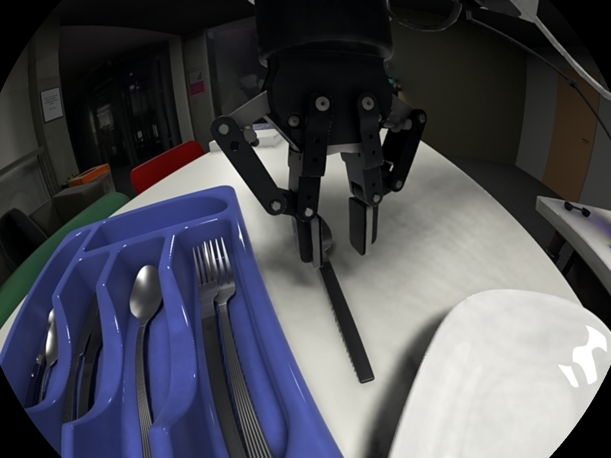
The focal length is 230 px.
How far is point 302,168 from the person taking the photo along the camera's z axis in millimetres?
113

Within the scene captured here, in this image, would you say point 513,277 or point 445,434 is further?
point 513,277

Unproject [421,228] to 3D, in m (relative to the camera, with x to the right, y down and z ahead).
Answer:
(0.142, 0.000, 0.257)

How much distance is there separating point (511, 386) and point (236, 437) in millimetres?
178

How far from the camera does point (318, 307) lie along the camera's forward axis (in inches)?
6.85

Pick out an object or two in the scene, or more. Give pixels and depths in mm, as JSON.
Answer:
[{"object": "butter knife", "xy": [91, 356], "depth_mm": 110}, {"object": "black handled spoon", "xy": [331, 286], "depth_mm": 183}, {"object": "black handled fork", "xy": [233, 445], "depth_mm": 81}, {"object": "ribbed knife", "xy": [92, 317], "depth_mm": 147}]

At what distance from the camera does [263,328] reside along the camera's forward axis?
11.0 centimetres

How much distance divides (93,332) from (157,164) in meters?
0.746

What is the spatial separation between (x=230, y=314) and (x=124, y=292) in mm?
109

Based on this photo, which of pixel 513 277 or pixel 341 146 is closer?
pixel 341 146

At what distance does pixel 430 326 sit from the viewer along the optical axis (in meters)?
0.147

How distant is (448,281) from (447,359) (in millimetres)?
105

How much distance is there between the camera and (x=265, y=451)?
0.080 meters

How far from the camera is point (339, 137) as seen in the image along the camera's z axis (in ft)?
0.376

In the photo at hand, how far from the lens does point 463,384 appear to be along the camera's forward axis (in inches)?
3.65

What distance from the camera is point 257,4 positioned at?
0.076 metres

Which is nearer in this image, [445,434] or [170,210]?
[445,434]

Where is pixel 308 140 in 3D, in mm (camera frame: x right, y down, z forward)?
(1, -43, 107)
